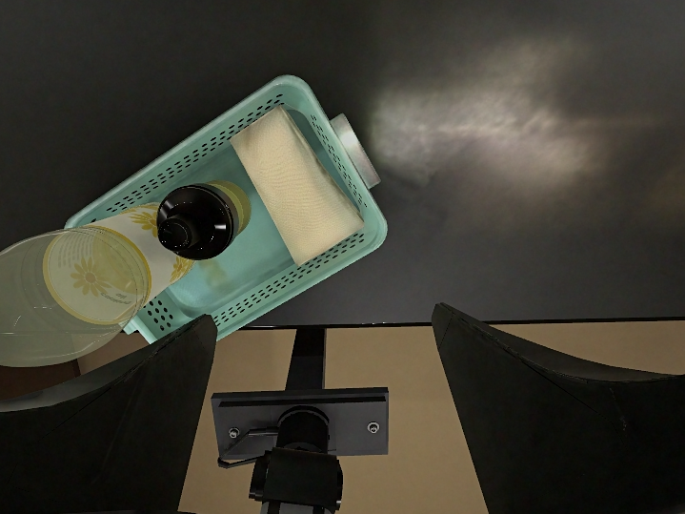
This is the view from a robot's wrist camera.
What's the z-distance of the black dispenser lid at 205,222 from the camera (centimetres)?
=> about 31.3cm
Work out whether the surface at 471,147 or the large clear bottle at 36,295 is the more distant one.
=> the surface at 471,147
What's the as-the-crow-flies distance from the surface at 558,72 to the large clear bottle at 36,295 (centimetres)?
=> about 47.2cm
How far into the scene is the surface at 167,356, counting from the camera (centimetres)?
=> about 10.8cm
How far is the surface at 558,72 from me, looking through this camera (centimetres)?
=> about 38.6cm
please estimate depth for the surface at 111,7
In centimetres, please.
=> about 36.1cm
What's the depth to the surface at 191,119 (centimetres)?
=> about 39.0cm
